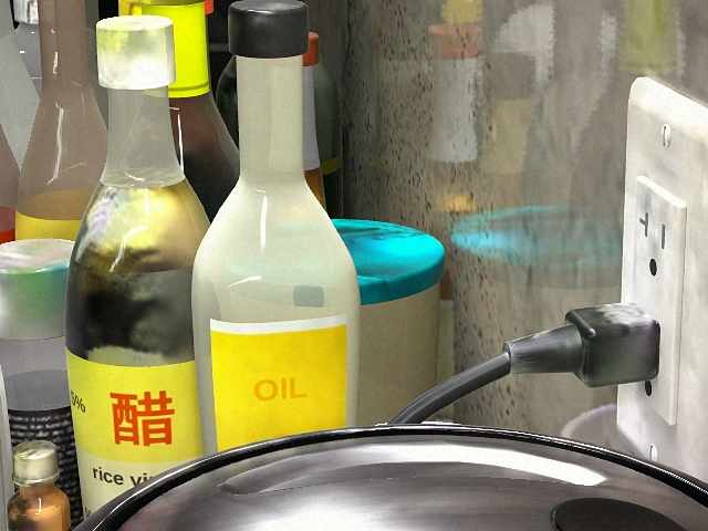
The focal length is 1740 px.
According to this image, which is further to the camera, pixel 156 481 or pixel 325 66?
pixel 325 66

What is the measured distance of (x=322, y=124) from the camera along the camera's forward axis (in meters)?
0.93

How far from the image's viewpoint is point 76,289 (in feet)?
2.29

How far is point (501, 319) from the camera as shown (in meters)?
0.69

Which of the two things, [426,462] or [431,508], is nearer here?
[431,508]

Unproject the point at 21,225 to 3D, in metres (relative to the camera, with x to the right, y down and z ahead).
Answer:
(-0.154, -0.019, 0.807)

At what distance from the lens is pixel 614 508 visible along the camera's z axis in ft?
0.93

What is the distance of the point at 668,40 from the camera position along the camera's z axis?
50.1 cm

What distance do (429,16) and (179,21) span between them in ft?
0.36

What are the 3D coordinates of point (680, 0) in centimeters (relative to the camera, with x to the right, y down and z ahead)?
(9.2, -7.4, 49.0)

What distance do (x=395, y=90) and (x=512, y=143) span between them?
0.640 ft

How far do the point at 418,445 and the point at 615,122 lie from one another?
0.842 feet

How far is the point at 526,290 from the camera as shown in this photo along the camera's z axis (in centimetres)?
65.5

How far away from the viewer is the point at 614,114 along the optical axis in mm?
549

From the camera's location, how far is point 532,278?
64.6 cm

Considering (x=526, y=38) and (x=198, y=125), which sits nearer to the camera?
(x=526, y=38)

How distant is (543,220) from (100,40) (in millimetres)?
189
